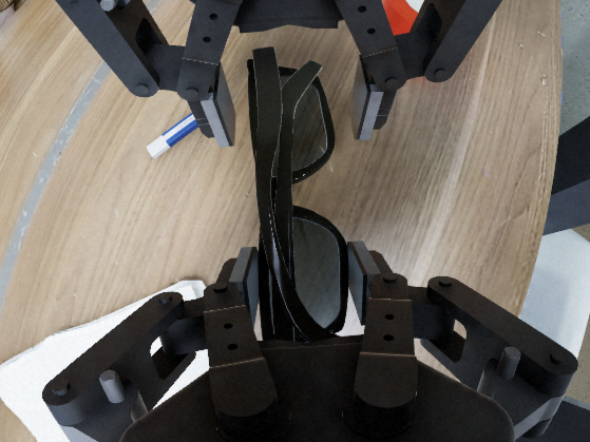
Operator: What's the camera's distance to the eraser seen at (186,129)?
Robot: About 27.4 cm.
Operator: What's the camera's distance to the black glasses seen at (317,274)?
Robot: About 15.4 cm.
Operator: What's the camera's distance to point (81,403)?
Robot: About 6.3 cm.
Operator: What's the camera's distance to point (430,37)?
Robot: About 11.2 cm.
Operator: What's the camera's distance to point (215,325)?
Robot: About 8.4 cm.
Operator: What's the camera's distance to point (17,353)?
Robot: About 24.4 cm.
